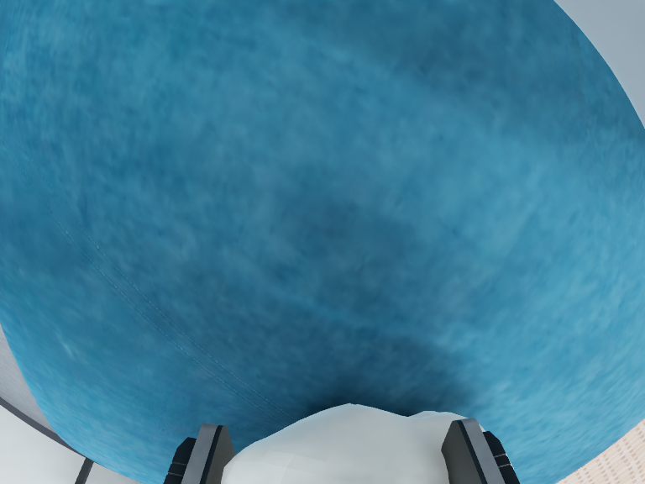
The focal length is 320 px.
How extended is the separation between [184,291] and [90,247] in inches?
1.84

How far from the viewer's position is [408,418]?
118mm

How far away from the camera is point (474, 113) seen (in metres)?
0.086

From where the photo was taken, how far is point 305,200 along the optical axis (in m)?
0.102

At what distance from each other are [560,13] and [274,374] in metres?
0.187

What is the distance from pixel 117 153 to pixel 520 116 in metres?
0.135

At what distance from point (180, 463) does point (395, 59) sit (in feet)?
0.430

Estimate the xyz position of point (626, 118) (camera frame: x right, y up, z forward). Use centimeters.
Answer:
(11.8, 4.8, 8.0)

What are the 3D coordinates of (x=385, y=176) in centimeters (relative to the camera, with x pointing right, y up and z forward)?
(2.0, 2.0, 9.7)

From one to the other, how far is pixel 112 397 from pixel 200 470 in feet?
0.518

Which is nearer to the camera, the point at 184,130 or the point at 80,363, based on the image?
the point at 184,130

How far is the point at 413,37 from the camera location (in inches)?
3.01

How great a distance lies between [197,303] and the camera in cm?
12.4

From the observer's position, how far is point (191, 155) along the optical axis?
0.095 meters

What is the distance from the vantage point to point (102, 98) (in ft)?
0.276

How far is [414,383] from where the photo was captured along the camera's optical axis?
0.148 meters

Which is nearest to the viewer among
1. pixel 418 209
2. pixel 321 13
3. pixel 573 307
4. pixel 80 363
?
pixel 321 13

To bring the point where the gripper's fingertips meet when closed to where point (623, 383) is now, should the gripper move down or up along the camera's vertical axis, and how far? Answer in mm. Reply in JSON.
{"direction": "down", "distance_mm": 54}

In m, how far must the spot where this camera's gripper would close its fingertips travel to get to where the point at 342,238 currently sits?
0.068

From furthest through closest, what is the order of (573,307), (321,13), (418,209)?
(573,307), (418,209), (321,13)

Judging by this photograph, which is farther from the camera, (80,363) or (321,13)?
(80,363)

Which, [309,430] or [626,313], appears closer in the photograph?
[309,430]

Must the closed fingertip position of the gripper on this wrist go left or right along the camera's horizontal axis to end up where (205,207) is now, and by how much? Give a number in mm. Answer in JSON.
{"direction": "left", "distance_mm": 45}

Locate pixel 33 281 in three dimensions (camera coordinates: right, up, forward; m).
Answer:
(-0.156, -0.021, 0.125)

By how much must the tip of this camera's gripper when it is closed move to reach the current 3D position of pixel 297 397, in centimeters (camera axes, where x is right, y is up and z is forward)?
(-1.9, -1.6, 6.3)

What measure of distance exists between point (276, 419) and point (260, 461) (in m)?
0.112

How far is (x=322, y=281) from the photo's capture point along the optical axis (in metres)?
0.117
